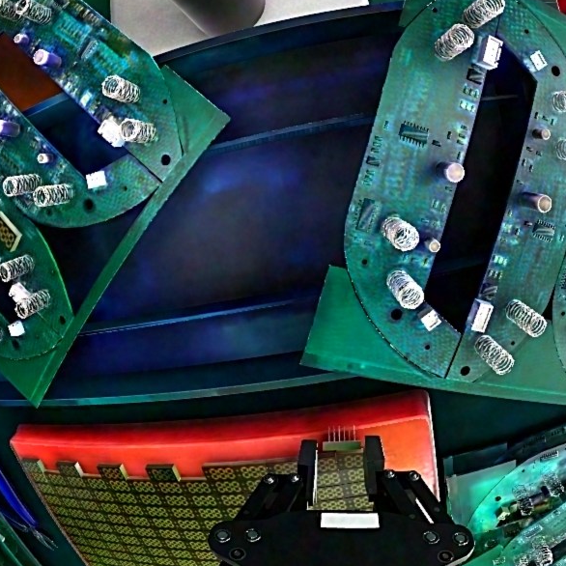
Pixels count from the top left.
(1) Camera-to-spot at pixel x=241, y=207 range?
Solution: Approx. 19.6 centimetres.
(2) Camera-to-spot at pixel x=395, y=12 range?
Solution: Approx. 13.8 centimetres.
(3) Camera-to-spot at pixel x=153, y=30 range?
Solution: Approx. 62.4 centimetres.
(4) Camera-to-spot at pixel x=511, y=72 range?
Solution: Approx. 14.3 centimetres.
